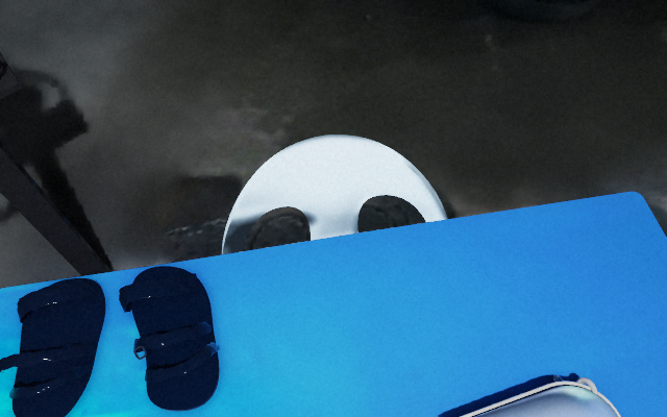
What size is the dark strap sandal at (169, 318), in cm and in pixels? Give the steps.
True size ≈ 18.9 cm
Edges: (155, 266), (194, 408)
Size in the image = √((194 - 155)² + (408 - 266)²) = 147 px
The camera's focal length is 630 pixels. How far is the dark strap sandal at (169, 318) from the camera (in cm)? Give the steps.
Distance = focal length × true size / size in the image = 630 × 18.9 / 147 = 81.0 cm
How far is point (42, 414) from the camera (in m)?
0.725
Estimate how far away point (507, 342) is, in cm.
76.1
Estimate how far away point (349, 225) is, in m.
1.034
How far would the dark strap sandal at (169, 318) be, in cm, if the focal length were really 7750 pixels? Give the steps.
Distance = focal length × true size / size in the image = 7750 × 18.9 / 147 = 996.4 cm
